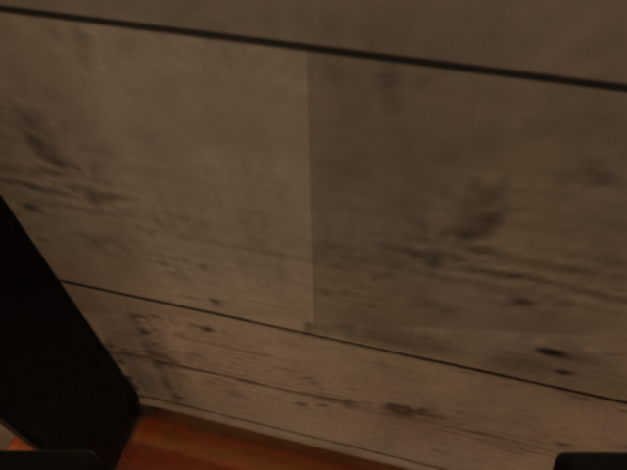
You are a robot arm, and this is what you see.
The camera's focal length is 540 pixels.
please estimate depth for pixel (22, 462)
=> 47 mm
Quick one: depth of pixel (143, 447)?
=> 274 mm
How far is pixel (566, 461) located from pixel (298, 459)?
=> 243 mm
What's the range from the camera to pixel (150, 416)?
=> 284 mm
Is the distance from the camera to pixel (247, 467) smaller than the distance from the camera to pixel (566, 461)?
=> no
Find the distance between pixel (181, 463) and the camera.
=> 269 mm
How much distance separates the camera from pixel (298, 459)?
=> 270 mm
